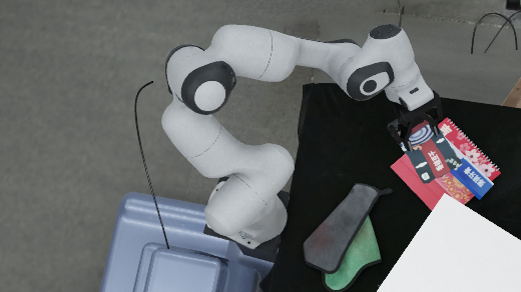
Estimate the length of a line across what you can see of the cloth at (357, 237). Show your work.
Physical size ≈ 18.3 cm
Edges: (330, 214), (381, 259)
Size in pixels = √((381 − 330)² + (259 − 214)²) = 68 px
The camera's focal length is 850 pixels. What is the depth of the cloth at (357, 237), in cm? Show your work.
Depth = focal length × physical size / size in pixels = 850 × 18.3 / 68 = 228.8 cm
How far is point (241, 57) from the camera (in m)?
1.784
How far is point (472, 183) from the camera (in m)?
2.232
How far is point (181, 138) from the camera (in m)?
1.854
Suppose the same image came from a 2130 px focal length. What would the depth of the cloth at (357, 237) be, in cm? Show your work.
Depth = focal length × physical size / size in pixels = 2130 × 18.3 / 68 = 573.2 cm
